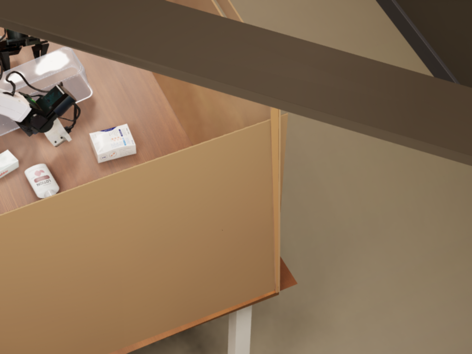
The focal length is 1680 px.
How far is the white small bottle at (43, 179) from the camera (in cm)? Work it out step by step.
Physical span ~ 6.2 cm
Opposite edges: (31, 186), (52, 175)
Apparent span = sqrt((52 - 31)**2 + (186 - 175)**2) = 24 px
Depth = focal length * physical span / apparent span = 1680 * 6.2 / 24 = 434.0 cm
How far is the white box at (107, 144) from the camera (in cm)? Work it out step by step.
Physical span ~ 11.1 cm
Opposite edges: (92, 148), (132, 138)
Apparent span = sqrt((132 - 92)**2 + (148 - 138)**2) = 41 px
Depth = focal length * physical span / apparent span = 1680 * 11.1 / 41 = 454.8 cm
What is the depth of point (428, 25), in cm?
562.9
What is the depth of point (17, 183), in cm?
444.7
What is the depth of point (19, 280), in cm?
372.1
